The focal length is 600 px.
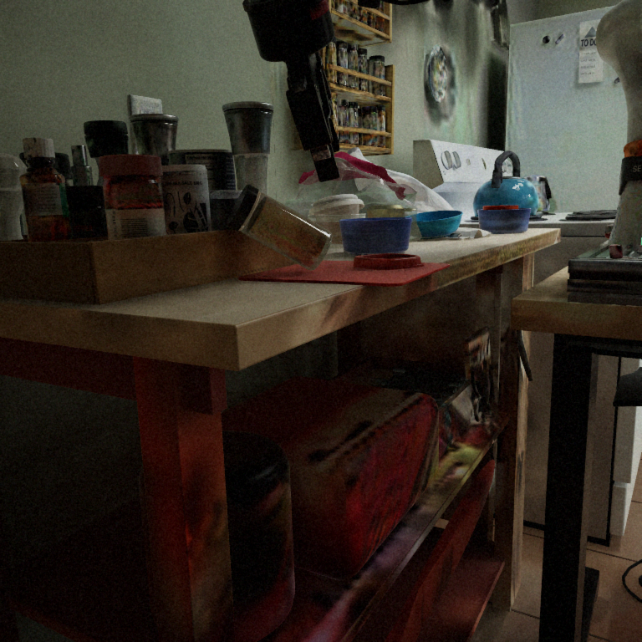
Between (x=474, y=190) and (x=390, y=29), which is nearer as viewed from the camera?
(x=390, y=29)

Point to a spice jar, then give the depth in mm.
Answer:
(298, 242), 629 mm

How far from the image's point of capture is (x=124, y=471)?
101.6cm

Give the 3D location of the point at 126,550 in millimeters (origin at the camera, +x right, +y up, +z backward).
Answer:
(-277, -327, -852)

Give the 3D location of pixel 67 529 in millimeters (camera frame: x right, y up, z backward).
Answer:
(-392, -322, -924)

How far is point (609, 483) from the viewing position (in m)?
1.640

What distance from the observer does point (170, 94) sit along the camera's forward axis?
1.045 m

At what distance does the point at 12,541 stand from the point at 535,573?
128.8 centimetres

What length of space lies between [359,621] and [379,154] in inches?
48.32

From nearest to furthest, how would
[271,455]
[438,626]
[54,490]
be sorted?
[271,455] → [54,490] → [438,626]

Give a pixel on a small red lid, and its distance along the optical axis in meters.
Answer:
(382, 261), 0.648 meters

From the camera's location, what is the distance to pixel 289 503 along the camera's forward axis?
68.2cm

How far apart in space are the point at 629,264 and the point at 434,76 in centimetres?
162.1

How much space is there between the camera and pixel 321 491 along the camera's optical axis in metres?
0.731

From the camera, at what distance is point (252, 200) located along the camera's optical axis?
0.612m

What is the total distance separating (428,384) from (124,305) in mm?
932

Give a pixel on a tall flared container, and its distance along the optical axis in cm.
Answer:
[247, 162], 73.9 cm

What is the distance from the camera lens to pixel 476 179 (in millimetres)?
1970

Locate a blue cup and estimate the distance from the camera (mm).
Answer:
(496,224), 1238 mm

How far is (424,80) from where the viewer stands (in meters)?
2.067

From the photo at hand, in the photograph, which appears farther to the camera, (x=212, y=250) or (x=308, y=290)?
(x=212, y=250)
